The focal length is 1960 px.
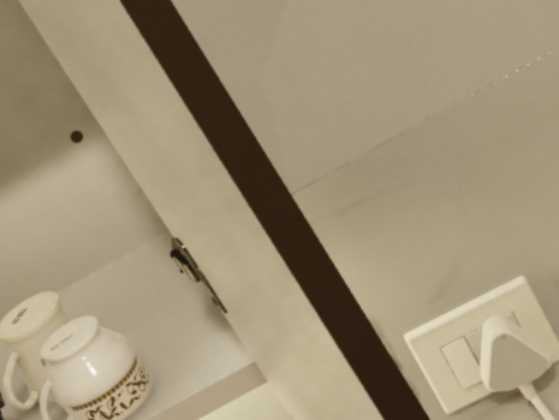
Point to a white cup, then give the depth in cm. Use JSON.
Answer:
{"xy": [93, 360], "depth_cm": 138.7}

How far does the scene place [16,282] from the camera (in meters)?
1.659

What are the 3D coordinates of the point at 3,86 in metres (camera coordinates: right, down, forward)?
(-0.224, -0.100, 1.589)

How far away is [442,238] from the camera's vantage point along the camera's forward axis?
1.661 m

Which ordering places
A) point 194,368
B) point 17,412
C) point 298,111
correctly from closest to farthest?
point 194,368
point 17,412
point 298,111

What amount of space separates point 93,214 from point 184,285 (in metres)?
0.140

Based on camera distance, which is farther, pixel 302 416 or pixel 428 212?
pixel 428 212

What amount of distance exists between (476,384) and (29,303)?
0.426m

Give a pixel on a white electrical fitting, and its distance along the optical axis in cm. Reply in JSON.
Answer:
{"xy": [509, 344], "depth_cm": 166.5}

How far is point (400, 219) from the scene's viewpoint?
165.1cm

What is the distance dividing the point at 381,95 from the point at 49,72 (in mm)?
271

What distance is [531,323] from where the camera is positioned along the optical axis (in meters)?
1.690

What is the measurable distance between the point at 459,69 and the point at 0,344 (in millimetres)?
444

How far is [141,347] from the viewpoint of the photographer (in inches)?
58.63

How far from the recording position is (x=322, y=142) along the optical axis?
161.7 centimetres

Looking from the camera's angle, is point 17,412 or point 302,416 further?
point 17,412

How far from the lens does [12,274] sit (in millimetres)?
1656

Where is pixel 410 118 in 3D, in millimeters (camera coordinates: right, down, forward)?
(108, -75, 1615)

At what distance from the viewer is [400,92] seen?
1606 millimetres
